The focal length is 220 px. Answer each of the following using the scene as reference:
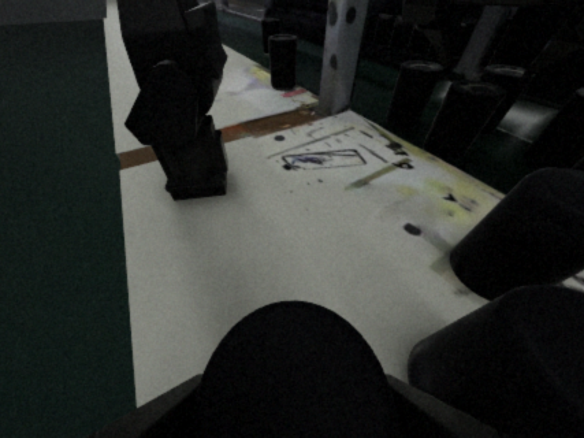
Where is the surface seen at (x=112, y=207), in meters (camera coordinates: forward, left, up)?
(1.263, 1.037, 0.067)

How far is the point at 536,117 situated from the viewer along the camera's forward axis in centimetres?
45.0

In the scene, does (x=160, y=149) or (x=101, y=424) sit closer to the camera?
(x=160, y=149)

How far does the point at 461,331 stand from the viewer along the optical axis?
4.30 inches

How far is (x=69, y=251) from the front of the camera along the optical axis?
105.8 cm

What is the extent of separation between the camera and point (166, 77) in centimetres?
16.0

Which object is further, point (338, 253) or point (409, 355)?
point (338, 253)

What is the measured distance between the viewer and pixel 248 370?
6.4cm

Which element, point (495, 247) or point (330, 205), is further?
point (330, 205)

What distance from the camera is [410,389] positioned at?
66mm

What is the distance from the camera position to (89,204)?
4.188 ft

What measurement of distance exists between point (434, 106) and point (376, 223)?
0.411 meters

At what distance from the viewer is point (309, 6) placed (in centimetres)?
90.8

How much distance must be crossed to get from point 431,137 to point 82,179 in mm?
1932

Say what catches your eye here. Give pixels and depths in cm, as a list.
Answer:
- black cylinder (546, 223): 13.4 cm
- white post (339, 14): 31.9 cm

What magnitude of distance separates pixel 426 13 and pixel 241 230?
11.68 inches

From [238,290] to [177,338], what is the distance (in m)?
0.054

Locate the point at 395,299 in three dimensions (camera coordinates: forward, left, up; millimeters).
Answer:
(184, -86, -66)
